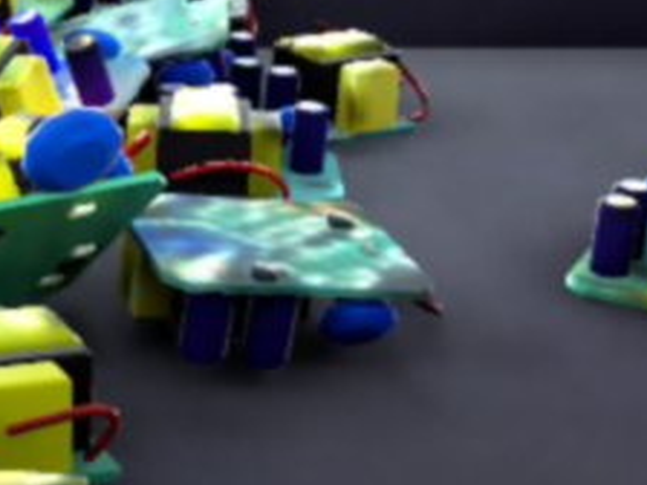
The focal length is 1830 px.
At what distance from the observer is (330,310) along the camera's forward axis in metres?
0.244

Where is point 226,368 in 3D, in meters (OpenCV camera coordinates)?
(-0.013, 0.017, 0.248)

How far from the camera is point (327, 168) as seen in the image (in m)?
0.323

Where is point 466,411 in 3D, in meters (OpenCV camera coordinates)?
(0.019, 0.022, 0.241)

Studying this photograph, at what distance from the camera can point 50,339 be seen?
0.209 m

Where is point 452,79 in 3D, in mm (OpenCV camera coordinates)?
(27, -34, 393)

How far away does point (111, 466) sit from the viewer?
20.9cm

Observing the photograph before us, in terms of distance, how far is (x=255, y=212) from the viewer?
10.27 inches

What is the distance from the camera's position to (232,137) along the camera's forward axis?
299mm

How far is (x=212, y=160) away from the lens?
0.300 metres

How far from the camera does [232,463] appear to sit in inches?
8.74

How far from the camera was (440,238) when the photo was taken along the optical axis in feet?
0.990
